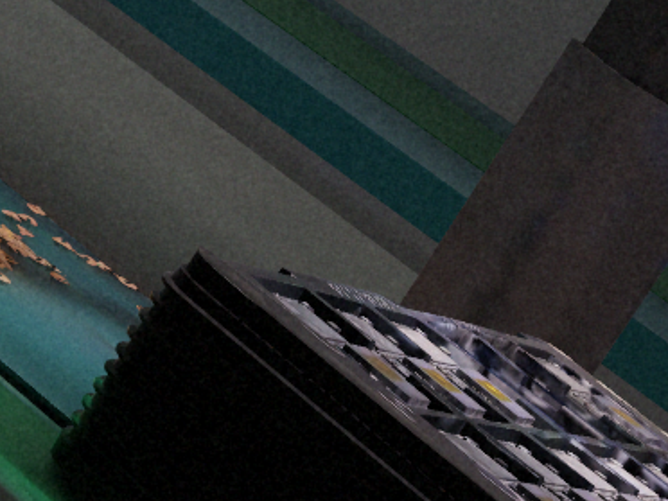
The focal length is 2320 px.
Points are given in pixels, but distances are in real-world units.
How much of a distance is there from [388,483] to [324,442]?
4.5 cm

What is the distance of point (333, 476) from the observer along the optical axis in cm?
128.6

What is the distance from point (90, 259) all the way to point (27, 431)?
0.446 m

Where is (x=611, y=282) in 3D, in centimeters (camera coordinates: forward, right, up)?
(214.5, 25.5, -3.0)

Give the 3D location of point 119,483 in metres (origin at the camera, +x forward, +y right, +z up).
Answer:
(1.348, -0.125, -0.136)

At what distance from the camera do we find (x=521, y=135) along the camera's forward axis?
219.8cm

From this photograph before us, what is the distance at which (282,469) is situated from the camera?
51.06 inches

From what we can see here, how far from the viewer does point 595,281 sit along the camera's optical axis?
84.26 inches

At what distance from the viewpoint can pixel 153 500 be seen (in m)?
1.332

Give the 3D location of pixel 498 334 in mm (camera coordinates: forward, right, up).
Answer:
(1732, 122, -63)

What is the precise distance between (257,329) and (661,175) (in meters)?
0.870

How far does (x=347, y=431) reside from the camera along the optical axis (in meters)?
1.285

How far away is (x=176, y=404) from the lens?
4.373ft

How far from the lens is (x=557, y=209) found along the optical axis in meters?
2.107

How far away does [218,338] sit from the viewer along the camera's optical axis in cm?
133.1
